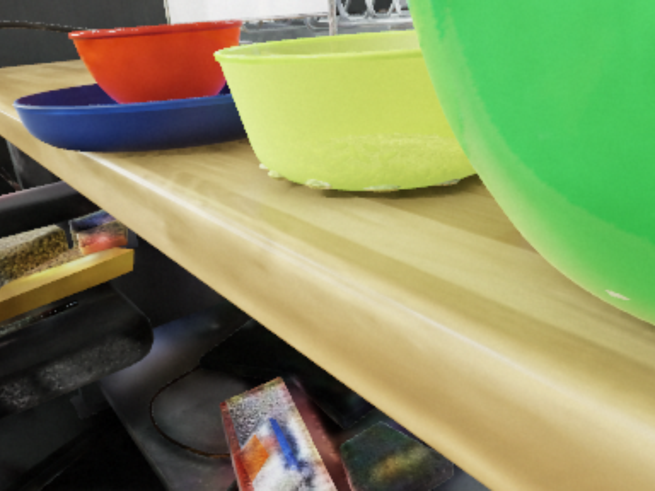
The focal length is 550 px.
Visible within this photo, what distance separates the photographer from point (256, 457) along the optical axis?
822 millimetres

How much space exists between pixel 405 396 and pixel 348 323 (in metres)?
0.022

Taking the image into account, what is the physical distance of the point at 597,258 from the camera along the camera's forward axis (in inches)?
3.44

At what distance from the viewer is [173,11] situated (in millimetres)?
533

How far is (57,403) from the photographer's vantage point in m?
1.296

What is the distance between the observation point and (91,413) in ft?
4.098

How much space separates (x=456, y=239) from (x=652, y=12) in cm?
9.4

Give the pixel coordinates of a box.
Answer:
(277, 462)

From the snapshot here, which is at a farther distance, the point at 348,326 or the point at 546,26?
the point at 348,326

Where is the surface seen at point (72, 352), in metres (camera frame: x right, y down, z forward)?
(-0.307, 0.128, 0.656)

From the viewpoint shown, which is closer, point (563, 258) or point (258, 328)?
point (563, 258)

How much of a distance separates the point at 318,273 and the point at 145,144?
0.154m

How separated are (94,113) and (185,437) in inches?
32.47

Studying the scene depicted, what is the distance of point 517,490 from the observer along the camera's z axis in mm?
106

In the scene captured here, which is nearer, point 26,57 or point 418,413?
point 418,413

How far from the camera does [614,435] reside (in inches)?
3.40

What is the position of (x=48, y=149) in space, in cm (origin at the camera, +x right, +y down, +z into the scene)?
(-18.9, -6.5, 36.9)

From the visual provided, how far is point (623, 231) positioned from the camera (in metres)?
0.077
